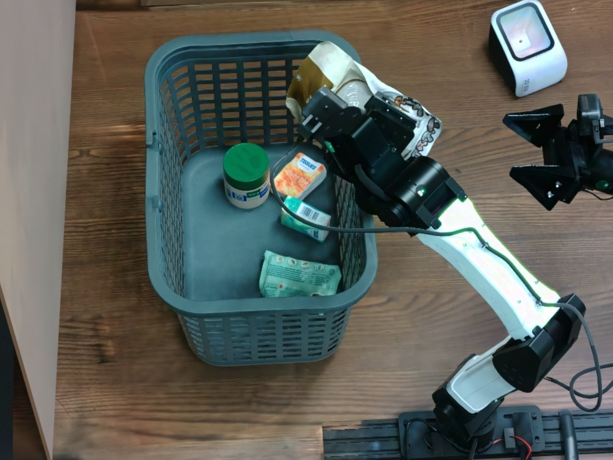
**Does the camera see the white black scanner at 526,22 at a greater distance than the gray plastic basket at 244,326? Yes or no?**
Yes.

**Guess how far the spot at pixel 366,51 is from the lens. In meters, please. Number only.**
2.95

**distance camera the spot at pixel 387,57
In meters, please. Number only.**
2.95

**dist the spot at pixel 58,43 to the gray plastic basket at 244,326? In meters, please. Number only.**
0.56

**What's the z-distance of the spot at pixel 533,402 from the camera? In meters, please. Number only.**
2.66

**Taking the spot at pixel 340,127 as the reference, how far behind it is the spot at pixel 407,87 in depth? In meters, please. Number only.**
0.72

